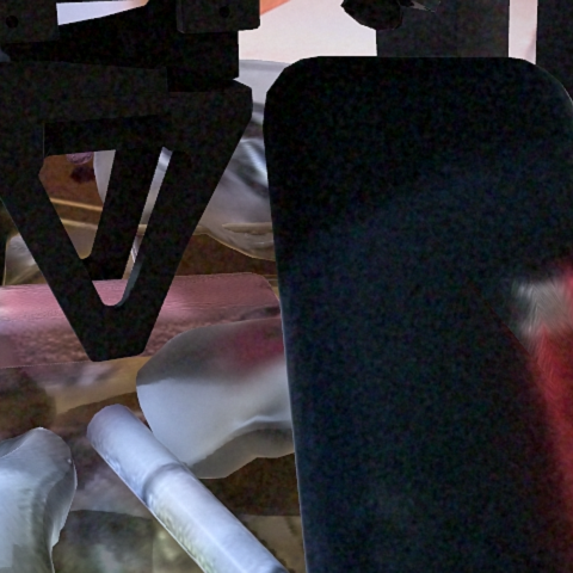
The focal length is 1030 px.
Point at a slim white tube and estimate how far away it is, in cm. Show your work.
Position in the image: (199, 522)
Edge pixels: (161, 523), (202, 483)
Span in pixels = √((202 - 161)² + (523 - 483)²) = 57 px
Physical span ≈ 1.4 cm
Distance from the camera = focal length · physical span / span in pixels = 1030 · 1.4 / 57 = 25.3 cm
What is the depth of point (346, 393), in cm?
21.4
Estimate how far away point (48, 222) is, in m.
0.245
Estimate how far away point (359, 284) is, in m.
0.229
